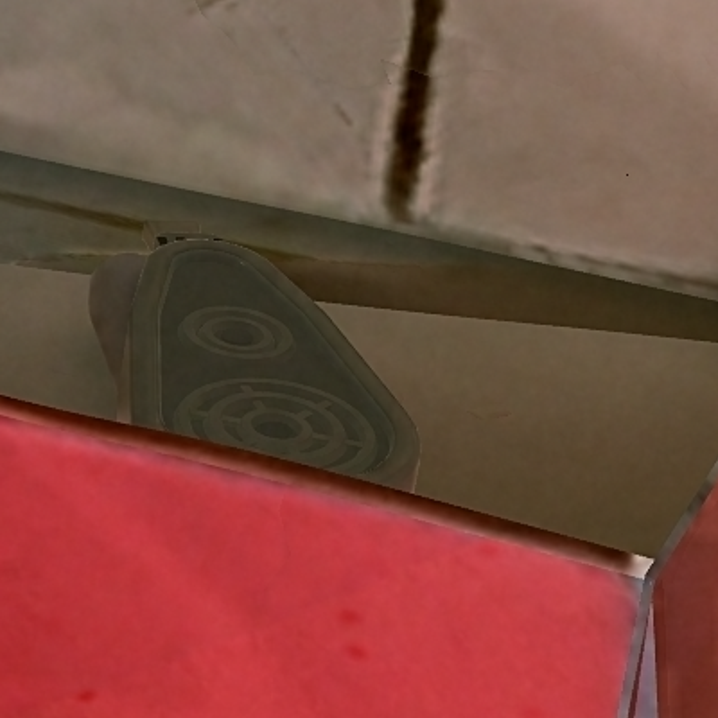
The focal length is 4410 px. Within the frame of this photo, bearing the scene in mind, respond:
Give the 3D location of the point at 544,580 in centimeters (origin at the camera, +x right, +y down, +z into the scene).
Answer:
(2.0, 2.4, 46.9)

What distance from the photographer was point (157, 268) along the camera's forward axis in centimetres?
66.4

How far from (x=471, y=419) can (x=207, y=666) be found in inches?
8.56

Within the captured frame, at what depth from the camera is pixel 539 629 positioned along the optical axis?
0.472m

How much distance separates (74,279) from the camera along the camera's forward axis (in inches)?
28.92

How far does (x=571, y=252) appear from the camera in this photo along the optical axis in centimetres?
75.1

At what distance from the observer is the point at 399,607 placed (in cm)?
47.8

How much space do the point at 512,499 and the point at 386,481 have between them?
68 millimetres

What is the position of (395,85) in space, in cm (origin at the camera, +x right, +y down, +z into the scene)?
(0.6, -4.6, 74.7)

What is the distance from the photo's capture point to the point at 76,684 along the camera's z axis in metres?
0.497

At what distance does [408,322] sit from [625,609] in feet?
0.878

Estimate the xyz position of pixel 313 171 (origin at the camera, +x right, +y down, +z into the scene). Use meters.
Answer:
(-0.008, -0.032, 0.759)

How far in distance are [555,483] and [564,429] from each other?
18mm

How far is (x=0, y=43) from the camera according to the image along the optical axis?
764mm

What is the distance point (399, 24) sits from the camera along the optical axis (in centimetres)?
74.2

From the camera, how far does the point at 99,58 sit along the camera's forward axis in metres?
0.760
